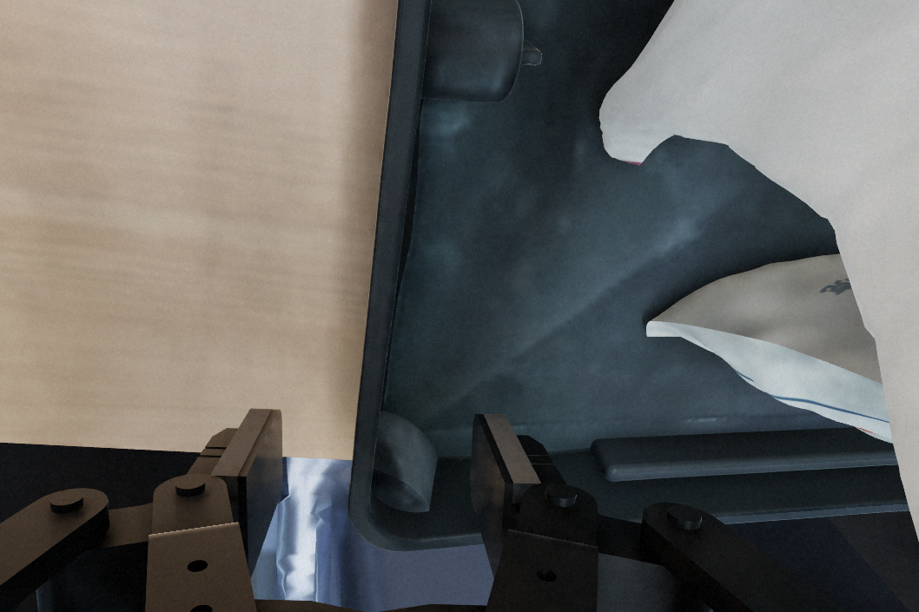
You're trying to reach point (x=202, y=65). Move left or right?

Left.

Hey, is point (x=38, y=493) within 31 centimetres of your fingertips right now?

Yep.

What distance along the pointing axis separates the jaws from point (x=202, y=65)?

0.5 centimetres.

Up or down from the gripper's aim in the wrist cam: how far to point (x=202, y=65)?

8.7 centimetres up.

